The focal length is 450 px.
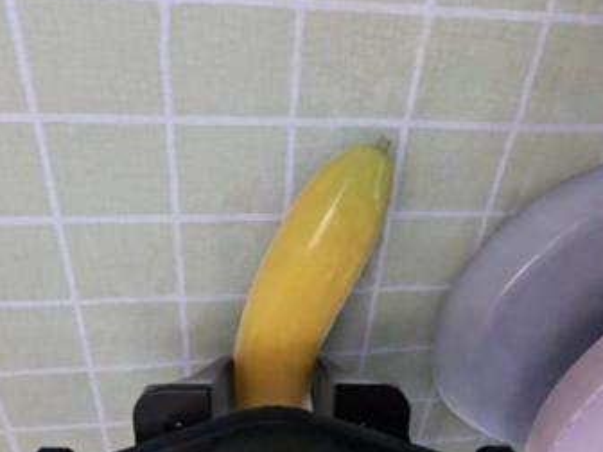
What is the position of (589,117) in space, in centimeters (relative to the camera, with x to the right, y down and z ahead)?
(12.0, -4.1, 20.9)

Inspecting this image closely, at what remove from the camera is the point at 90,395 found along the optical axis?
0.213m

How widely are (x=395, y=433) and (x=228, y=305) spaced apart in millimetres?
103

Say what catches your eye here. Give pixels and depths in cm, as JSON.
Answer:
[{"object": "yellow banana", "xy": [273, 339], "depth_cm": 16.8}]

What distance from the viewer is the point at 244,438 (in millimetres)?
102

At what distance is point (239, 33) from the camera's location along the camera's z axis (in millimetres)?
170

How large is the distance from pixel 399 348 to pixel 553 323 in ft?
0.247

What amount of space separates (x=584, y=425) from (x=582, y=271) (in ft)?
0.238

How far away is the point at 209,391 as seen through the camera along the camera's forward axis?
0.127 m

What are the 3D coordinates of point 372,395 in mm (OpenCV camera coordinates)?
(21, 54, 132)

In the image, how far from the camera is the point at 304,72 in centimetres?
17.9

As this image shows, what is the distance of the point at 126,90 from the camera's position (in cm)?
16.8

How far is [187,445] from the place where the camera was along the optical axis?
106 mm

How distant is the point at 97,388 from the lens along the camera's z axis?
0.212m
